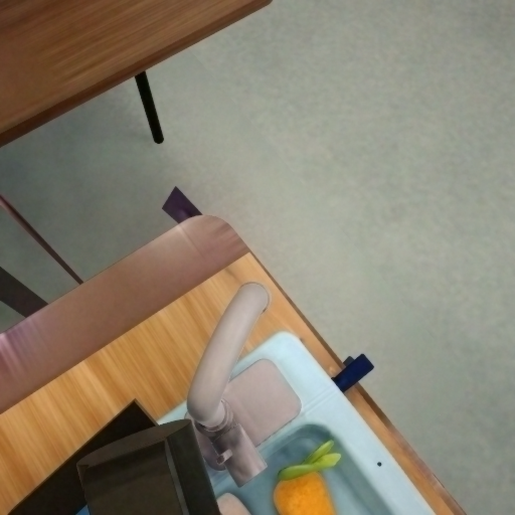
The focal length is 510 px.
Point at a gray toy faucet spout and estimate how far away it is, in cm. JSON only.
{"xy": [245, 318], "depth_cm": 27.7}
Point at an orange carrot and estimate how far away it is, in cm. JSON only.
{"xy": [303, 488], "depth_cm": 40.4}
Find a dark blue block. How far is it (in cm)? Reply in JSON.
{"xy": [361, 362], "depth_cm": 46.6}
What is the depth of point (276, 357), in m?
0.429
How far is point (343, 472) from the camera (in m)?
0.435
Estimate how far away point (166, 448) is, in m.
0.222
